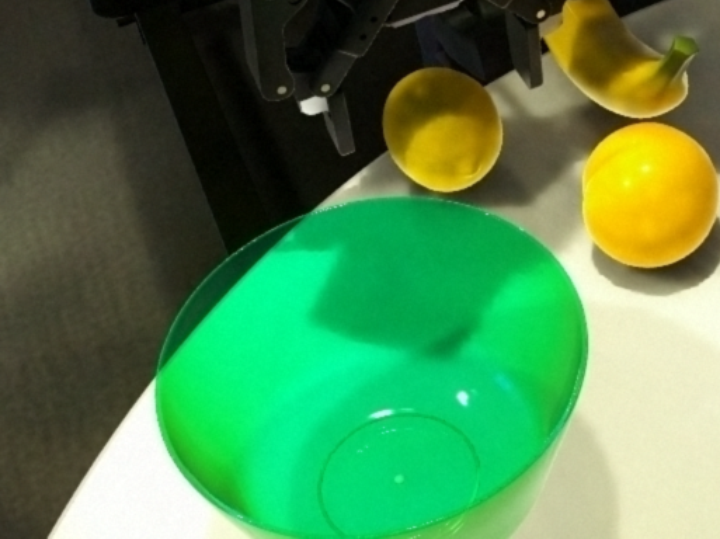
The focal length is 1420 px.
[request] camera to the yellow orange toy fruit near 675,200 distance pls
Options: 376 millimeters | 582 millimeters
[reply] 582 millimeters
[request] Hey, how wide's the toy lemon?
Options: 126 millimeters | 278 millimeters | 58 millimeters | 611 millimeters
[reply] 58 millimeters
